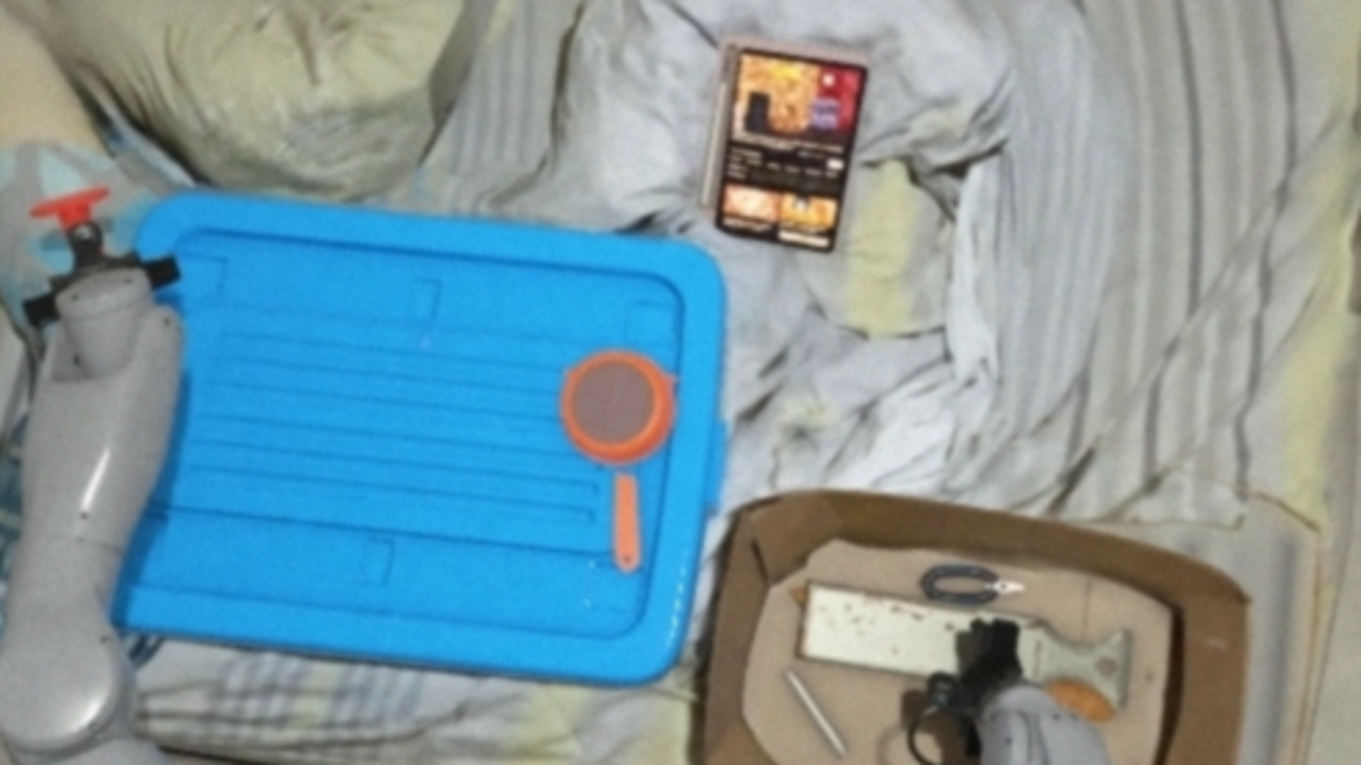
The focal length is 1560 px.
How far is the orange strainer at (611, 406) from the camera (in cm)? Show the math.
Real size ≈ 12.8 cm
Endpoints: (559, 398), (673, 417)
Apparent size = sqrt((673 - 559)^2 + (417 - 398)^2) = 116 px
Distance from the camera = focal length * real size / apparent size = 1560 * 12.8 / 116 = 172.1 cm
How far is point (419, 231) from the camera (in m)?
1.836
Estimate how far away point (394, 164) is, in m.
1.910
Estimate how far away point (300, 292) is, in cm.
183.0
